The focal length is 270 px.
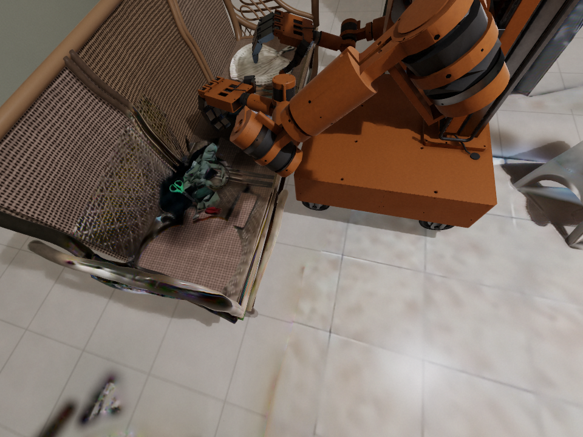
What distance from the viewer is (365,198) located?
3.172ft

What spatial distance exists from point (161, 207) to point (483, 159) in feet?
3.638

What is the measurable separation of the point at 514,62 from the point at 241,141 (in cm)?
73.4

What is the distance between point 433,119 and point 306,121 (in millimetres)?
208

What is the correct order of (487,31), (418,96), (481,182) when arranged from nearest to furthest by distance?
(487,31) < (418,96) < (481,182)

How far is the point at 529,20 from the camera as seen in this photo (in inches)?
26.08

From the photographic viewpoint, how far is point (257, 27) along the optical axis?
1.039 m

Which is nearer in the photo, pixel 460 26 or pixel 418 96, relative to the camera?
pixel 460 26

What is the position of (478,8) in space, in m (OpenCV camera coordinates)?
(0.221, -0.253, 0.344)

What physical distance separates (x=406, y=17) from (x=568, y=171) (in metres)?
1.046

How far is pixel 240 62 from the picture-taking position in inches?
51.41

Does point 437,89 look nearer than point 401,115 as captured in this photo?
Yes

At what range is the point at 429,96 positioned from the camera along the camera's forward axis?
1.445 ft

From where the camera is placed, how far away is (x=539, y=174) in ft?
3.684

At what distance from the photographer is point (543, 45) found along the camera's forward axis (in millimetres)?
689

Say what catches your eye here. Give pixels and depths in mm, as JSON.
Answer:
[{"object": "crumpled teal cloth", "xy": [202, 197], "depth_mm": 960}, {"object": "black cloth", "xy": [180, 204], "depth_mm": 956}, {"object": "white plastic stool", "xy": [569, 169], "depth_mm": 1032}]

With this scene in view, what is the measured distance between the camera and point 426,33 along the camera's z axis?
0.344 metres

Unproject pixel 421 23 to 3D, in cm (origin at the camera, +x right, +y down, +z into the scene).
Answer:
(15.8, -24.2, 34.8)
